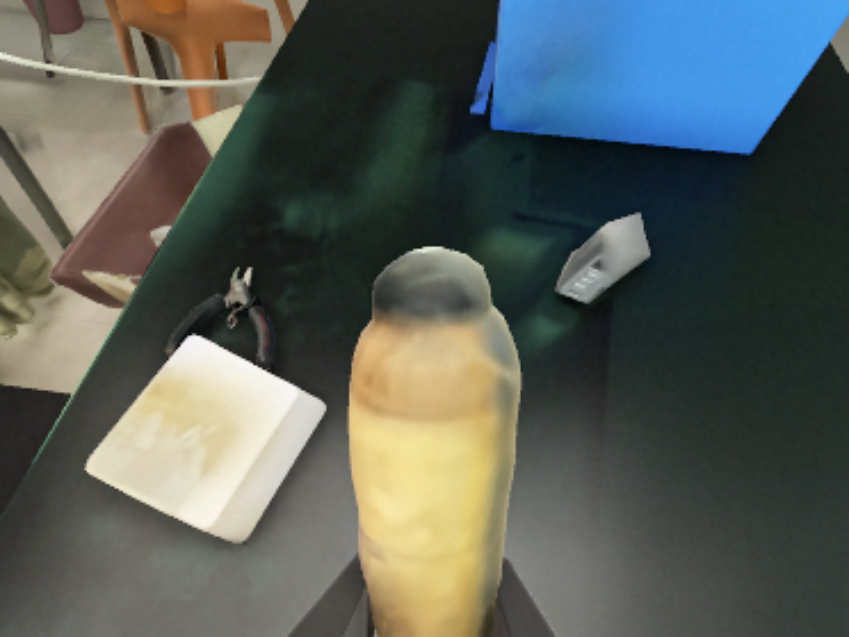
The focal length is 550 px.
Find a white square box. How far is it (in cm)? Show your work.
Position in the image: (199, 407)
Edge pixels: (164, 513), (247, 360)
Size in the image = sqrt((247 - 164)^2 + (513 - 360)^2) = 174 px
Actual size: about 8.3 cm
Distance from the camera = focal length * actual size / size in the image = 550 * 8.3 / 174 = 26.2 cm
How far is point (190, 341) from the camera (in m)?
0.30
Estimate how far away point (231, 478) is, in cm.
25.6
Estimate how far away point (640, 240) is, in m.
0.39
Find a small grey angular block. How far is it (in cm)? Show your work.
Position in the image: (628, 236)
Edge pixels: (587, 239), (618, 279)
Size in the image = sqrt((618 - 587)^2 + (279 - 239)^2) = 51 px
Actual size: about 3.6 cm
Distance from the camera = focal length * actual size / size in the image = 550 * 3.6 / 51 = 38.8 cm
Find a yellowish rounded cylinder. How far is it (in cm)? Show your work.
Position in the image: (453, 521)
Edge pixels: (349, 452), (515, 452)
Size in the image = 515 - 349 = 166 px
Actual size: about 2.4 cm
Distance from the camera = focal length * actual size / size in the image = 550 * 2.4 / 166 = 8.0 cm
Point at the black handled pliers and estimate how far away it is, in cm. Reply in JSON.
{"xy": [265, 352], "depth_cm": 32.3}
